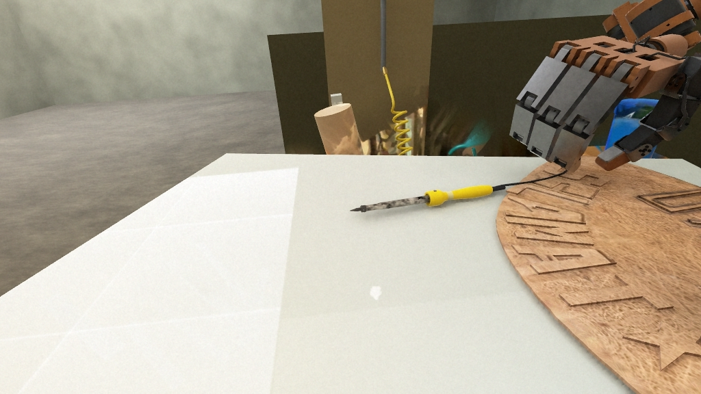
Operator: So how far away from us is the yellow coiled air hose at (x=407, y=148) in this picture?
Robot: 132.1 cm
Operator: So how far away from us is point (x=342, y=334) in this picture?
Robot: 27.0 cm
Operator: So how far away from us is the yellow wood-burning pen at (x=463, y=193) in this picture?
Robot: 46.1 cm
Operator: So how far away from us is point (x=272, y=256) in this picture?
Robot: 37.3 cm
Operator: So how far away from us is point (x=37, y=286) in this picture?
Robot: 34.6 cm
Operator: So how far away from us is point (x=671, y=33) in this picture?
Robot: 52.3 cm
